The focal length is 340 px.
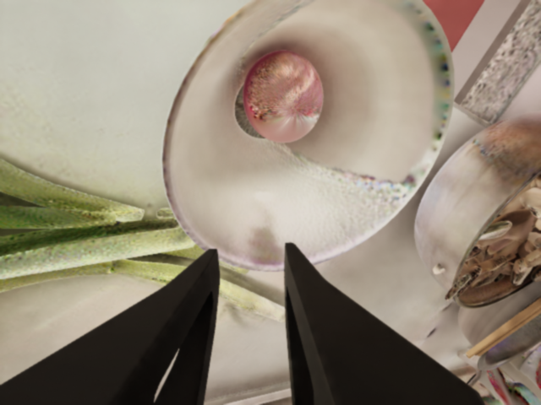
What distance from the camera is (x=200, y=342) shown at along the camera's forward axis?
0.100 metres

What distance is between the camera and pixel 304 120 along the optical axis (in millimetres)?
176

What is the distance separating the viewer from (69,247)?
0.171m

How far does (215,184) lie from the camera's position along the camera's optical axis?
0.171 meters

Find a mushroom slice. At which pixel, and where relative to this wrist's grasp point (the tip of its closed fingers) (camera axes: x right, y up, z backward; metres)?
(534, 260), offset (0.207, -0.024, -0.142)

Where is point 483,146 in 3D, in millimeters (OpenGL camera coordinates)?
(156, 41, -252)

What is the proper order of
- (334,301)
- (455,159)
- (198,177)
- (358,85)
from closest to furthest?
(334,301) < (198,177) < (358,85) < (455,159)

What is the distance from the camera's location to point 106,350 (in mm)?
57

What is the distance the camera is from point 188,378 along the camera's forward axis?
9.4 centimetres

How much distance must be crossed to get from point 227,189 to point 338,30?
0.091m

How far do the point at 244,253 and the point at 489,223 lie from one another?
0.169 m

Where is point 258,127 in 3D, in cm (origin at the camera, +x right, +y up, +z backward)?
(-0.6, 3.8, -17.7)

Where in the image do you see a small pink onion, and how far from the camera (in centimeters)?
(296, 89), 16.4 centimeters

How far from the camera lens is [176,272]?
23.0 centimetres

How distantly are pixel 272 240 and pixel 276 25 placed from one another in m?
0.103

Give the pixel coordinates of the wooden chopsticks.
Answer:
(514, 321)

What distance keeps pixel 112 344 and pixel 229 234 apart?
109 mm

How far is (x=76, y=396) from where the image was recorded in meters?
0.047

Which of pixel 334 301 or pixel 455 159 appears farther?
pixel 455 159

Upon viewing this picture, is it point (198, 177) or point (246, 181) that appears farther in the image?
point (246, 181)
